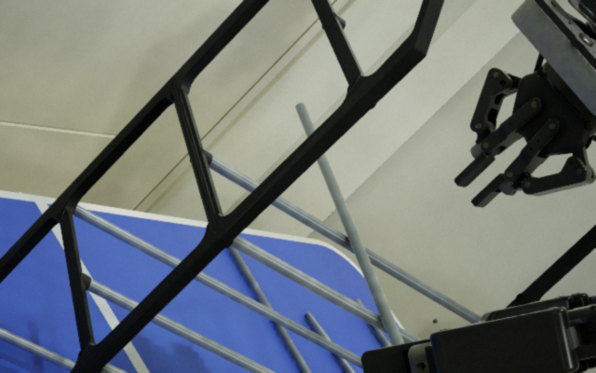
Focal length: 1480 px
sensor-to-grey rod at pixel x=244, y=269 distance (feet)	5.4
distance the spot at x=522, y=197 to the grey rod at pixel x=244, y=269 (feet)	1.7
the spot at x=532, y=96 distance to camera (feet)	4.3
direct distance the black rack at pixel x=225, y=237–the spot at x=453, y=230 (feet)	3.7
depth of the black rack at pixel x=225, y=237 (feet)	3.1
